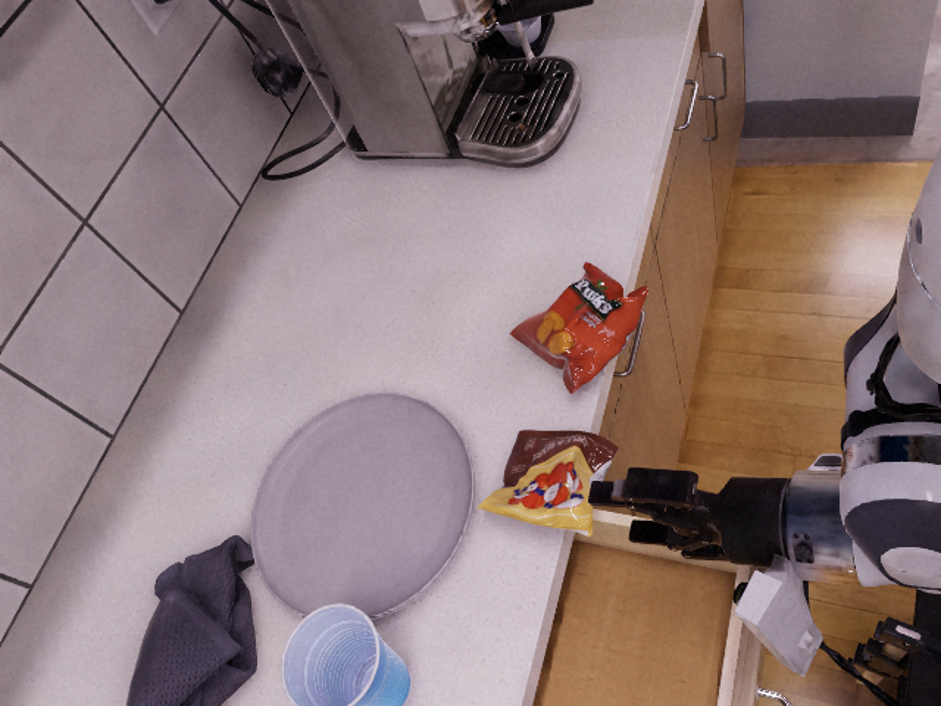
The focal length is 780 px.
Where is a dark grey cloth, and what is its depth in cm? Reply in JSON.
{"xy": [188, 649], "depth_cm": 78.0}
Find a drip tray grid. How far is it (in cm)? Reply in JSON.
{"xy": [549, 109], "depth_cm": 104.9}
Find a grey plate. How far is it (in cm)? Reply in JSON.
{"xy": [385, 508], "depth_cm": 85.0}
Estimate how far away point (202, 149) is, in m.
1.127
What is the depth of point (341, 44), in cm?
98.2
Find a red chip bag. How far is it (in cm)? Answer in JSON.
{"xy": [588, 339], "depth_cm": 83.6}
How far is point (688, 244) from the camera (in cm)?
144.6
